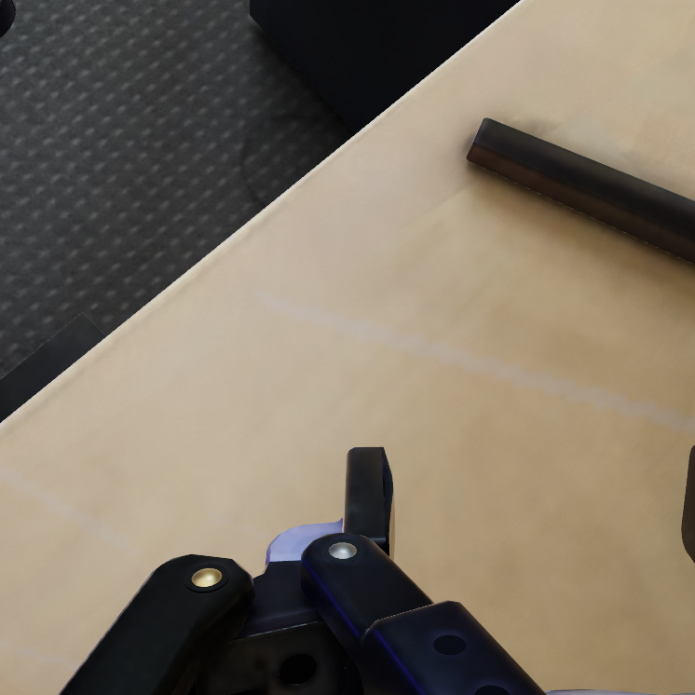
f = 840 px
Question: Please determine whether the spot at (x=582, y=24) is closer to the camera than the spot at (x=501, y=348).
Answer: no

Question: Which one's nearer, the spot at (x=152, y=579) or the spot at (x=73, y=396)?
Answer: spot at (x=152, y=579)

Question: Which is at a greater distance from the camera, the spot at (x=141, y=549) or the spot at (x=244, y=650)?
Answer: spot at (x=141, y=549)

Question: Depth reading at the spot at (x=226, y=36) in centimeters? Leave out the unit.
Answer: 124.0

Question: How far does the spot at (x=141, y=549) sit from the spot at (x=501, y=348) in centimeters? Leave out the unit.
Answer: 14.5

